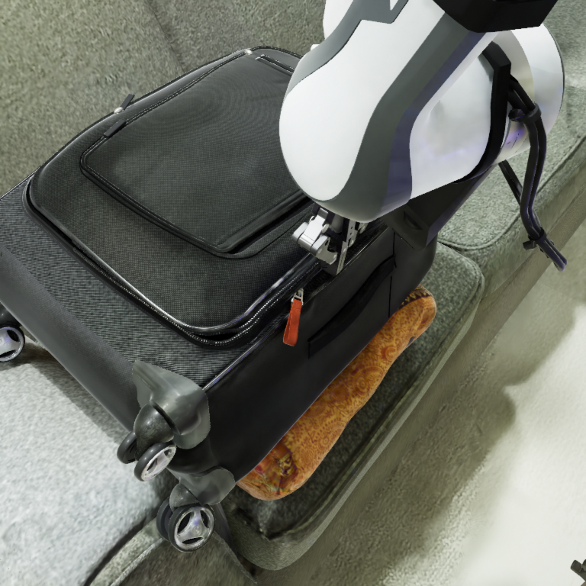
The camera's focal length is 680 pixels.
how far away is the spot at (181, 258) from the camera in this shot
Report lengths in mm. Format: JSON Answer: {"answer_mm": 655}
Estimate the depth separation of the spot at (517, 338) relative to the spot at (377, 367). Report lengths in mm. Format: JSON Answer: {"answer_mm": 693}
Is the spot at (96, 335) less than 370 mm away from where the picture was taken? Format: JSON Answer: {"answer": false}
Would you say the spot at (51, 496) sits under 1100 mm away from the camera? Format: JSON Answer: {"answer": true}
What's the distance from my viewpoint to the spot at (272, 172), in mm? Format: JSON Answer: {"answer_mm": 715}
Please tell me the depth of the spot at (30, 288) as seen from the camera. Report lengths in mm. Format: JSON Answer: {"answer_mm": 713}
